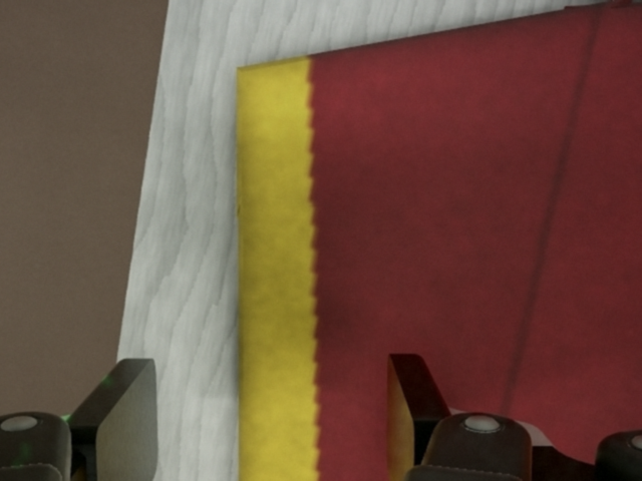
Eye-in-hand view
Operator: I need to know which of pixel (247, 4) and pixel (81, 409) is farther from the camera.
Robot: pixel (247, 4)
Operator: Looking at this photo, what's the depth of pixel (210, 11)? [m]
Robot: 0.149 metres
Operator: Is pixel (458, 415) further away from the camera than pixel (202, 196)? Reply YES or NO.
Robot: NO
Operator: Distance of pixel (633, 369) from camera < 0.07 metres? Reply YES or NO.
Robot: NO
